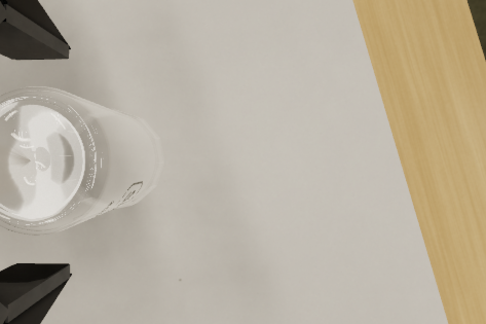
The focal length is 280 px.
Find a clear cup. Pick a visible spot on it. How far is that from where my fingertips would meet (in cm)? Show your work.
Where the fingertips would meet: pixel (66, 160), depth ≈ 15.2 cm
Clear cup: pixel (38, 142), depth ≈ 13.1 cm
Forward = object depth − fingertip depth = 13.1 − 15.2 = -2.1 cm
Right of the fingertips ≈ -0.1 cm
Down from the fingertips ≈ -0.9 cm
Total distance = √(forward² + right² + down²) = √((-2.1)² + (-0.1)² + (-0.9)²) = 2.3 cm
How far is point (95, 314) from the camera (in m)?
0.228
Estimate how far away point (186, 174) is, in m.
0.227
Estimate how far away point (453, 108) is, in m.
0.240
